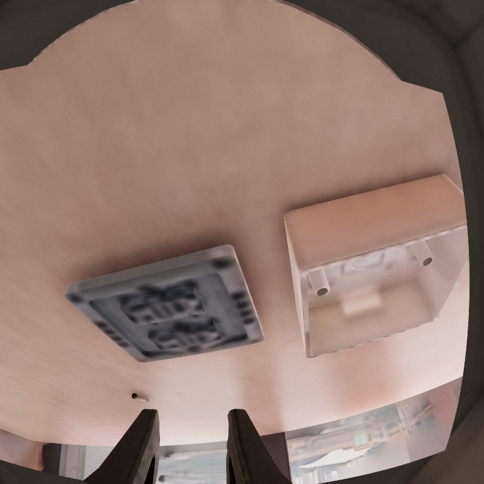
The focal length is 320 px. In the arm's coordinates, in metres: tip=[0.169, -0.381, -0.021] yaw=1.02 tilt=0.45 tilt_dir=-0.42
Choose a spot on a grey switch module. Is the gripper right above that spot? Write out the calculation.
Grey switch module: at (175, 311)
Going straight down, the gripper lands at: (188, 277)
Offset right in the image ~ -0.007 m
Offset up in the image ~ -0.023 m
Image right, in the arm's axes = (cos(yaw), sin(yaw)) = (cos(1.02), sin(1.02)) = (0.523, 0.852)
Image up, in the arm's axes = (-sin(yaw), cos(yaw)) = (-0.852, 0.523)
Move = offset right * image right + offset up * image up = -0.007 * (0.523, 0.852) + (-0.023) * (-0.852, 0.523) = (0.016, -0.018) m
New position = tip + move = (0.169, -0.381) + (0.016, -0.018) = (0.185, -0.399) m
Distance to move = sqrt(0.016**2 + (-0.018)**2) = 0.024 m
Lined up (within 0.02 m)? 0.024 >= 0.02, so no
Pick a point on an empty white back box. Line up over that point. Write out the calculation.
Empty white back box: at (370, 259)
Going straight down, the gripper lands at: (188, 277)
Offset right in the image ~ 0.097 m
Offset up in the image ~ -0.009 m (measured parallel to the ground, though from here the point appears above the landing spot)
Image right, in the arm's axes = (cos(yaw), sin(yaw)) = (cos(1.02), sin(1.02)) = (0.523, 0.852)
Image up, in the arm's axes = (-sin(yaw), cos(yaw)) = (-0.852, 0.523)
Move = offset right * image right + offset up * image up = 0.097 * (0.523, 0.852) + (-0.009) * (-0.852, 0.523) = (0.058, 0.078) m
New position = tip + move = (0.169, -0.381) + (0.058, 0.078) = (0.227, -0.303) m
Distance to move = sqrt(0.058**2 + 0.078**2) = 0.097 m
Lined up to begin with (within 0.02 m)? 0.097 >= 0.02, so no
